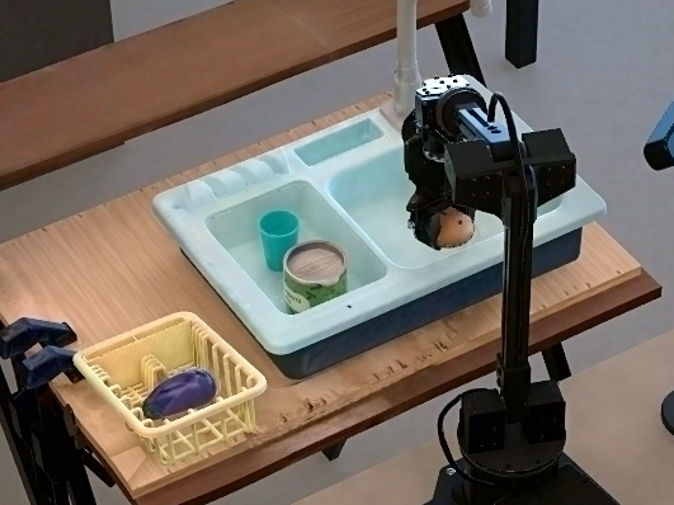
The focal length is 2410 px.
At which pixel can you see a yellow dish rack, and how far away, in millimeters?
[107,371], 2339 millimeters

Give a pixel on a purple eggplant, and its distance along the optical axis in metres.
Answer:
[168,402], 2.297 metres

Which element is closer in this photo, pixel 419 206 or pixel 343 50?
pixel 419 206

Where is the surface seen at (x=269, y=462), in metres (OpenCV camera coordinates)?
(-0.064, 0.200, 2.298)

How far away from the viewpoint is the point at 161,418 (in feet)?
7.56

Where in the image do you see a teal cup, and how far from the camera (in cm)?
(284, 234), 244.0 cm

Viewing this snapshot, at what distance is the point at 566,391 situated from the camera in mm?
2369

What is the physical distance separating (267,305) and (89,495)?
30.9cm

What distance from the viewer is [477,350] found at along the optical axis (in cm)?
240.5

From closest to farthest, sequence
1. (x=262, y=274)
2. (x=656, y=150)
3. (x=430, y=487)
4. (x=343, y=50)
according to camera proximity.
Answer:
(x=656, y=150) < (x=430, y=487) < (x=262, y=274) < (x=343, y=50)

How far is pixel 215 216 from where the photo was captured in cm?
242.7

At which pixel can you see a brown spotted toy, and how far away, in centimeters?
(458, 222), 237.4 centimeters

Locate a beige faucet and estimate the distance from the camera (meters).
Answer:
[481,3], 2.432 meters

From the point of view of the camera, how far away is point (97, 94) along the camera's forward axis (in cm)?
255.1

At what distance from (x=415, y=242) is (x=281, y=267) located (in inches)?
5.75

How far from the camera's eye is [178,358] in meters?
2.37

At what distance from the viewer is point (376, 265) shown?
93.63 inches

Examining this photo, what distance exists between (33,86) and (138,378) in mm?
387

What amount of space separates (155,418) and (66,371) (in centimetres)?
11.4

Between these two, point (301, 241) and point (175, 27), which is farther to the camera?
point (175, 27)

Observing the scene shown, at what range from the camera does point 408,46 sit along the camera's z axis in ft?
8.09

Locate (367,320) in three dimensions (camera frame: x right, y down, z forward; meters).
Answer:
(0.030, 0.066, 2.347)
